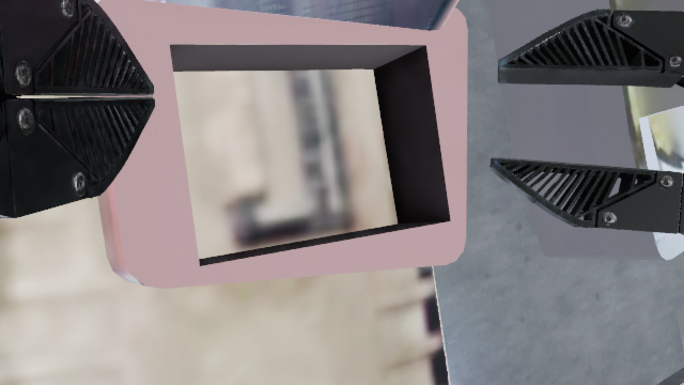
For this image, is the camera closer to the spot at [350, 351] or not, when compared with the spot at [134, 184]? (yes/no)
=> no
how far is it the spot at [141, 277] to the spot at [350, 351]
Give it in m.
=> 0.119 m
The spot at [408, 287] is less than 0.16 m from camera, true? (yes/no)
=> no
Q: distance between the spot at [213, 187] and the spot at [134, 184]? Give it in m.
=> 0.058 m
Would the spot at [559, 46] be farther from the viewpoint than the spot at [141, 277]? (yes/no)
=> yes
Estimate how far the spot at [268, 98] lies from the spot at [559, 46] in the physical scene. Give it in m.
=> 0.131 m
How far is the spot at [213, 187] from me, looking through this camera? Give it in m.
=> 0.270 m
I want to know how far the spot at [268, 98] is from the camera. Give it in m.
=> 0.290 m
